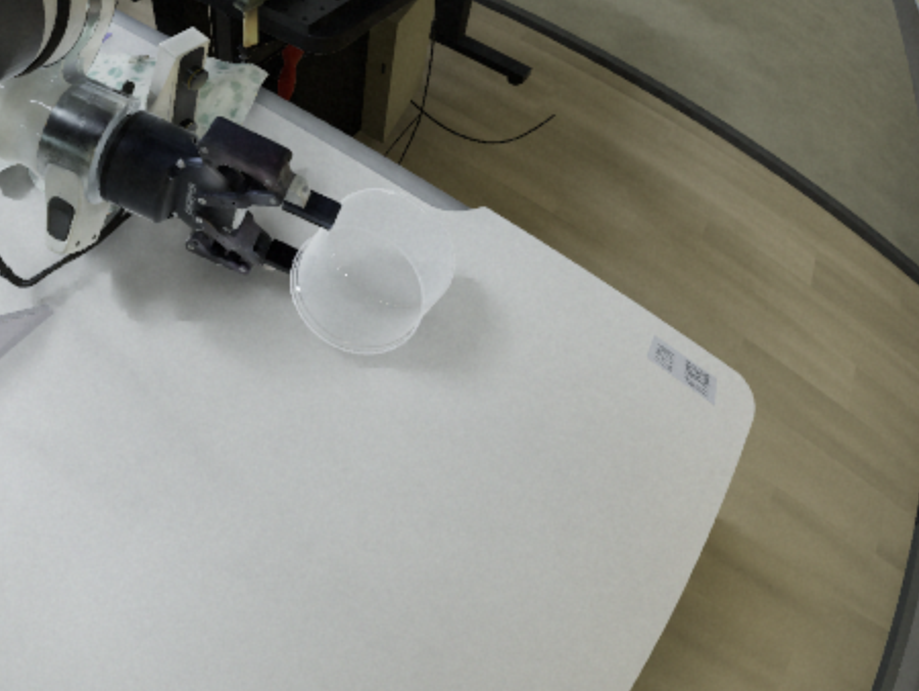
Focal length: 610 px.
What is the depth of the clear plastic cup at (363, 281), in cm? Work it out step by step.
Actual size ≈ 12.5 cm
Edge pixels: (318, 334), (428, 209)
Size in pixels = √((428 − 318)² + (334 − 209)²) = 167 px
Distance from the camera = focal length × actual size / size in pixels = 610 × 12.5 / 167 = 45.7 cm
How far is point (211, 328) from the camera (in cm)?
48.5
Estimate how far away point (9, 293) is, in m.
0.484
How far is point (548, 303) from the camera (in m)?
0.523
